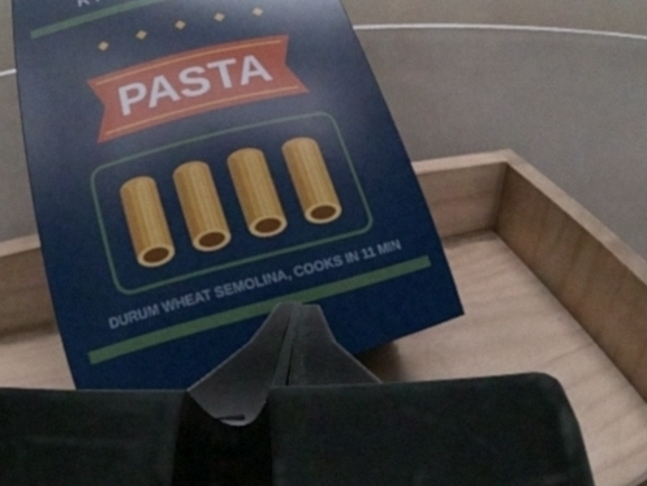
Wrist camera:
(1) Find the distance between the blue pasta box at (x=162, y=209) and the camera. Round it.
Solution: 7 inches
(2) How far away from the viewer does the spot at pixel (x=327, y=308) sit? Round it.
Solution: 7 inches
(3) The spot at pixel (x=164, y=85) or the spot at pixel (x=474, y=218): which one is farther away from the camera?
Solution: The spot at pixel (x=474, y=218)
